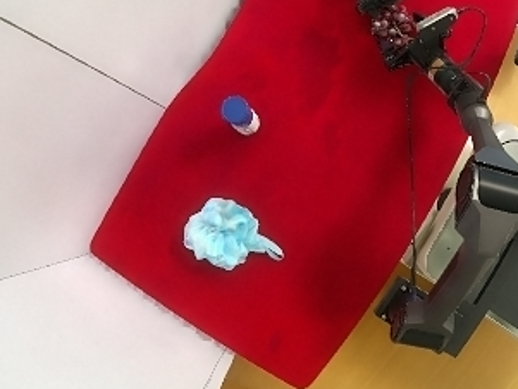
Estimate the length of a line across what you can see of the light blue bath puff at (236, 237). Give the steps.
True span ≈ 11.8 cm
Opposite edges: (210, 261), (256, 219)
Span in the image = sqrt((256 - 210)^2 + (261 - 219)^2) = 62 px
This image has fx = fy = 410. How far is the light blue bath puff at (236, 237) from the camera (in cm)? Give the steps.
Depth = focal length * true span / span in the image = 410 * 11.8 / 62 = 78.0 cm
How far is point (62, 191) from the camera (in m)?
0.71
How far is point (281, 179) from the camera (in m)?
0.85
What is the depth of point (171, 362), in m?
0.73
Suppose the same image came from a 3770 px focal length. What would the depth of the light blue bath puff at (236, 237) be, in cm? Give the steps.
Depth = focal length * true span / span in the image = 3770 * 11.8 / 62 = 717.5 cm
